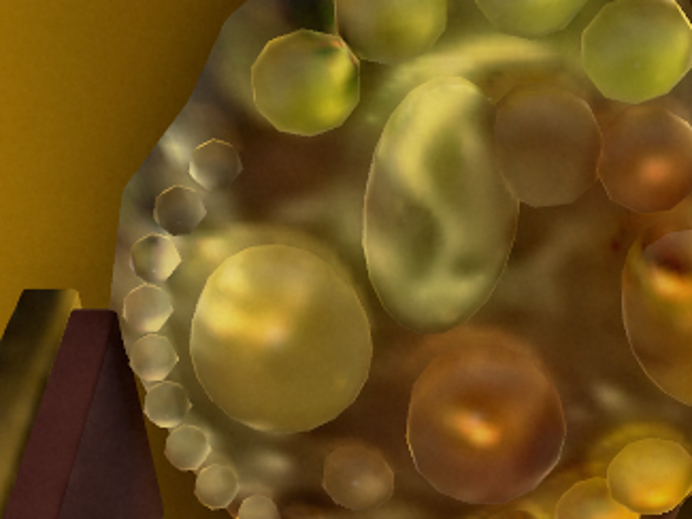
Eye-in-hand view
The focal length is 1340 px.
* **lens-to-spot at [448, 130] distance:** 7.7 cm
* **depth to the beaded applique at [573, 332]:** 8.8 cm
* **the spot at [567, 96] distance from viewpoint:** 7.7 cm
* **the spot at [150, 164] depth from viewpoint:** 8.4 cm
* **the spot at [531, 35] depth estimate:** 7.3 cm
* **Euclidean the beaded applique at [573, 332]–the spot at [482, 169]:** 1.6 cm
